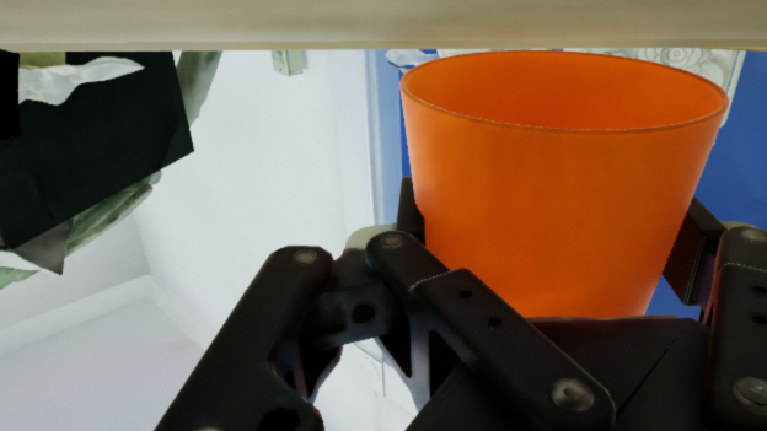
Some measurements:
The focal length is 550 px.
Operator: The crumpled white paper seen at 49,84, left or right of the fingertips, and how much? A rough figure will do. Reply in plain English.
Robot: Seen from the wrist camera, the crumpled white paper seen at 49,84 is offset from the fingertips by 23cm to the left.
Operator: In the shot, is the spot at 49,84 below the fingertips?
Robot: No.
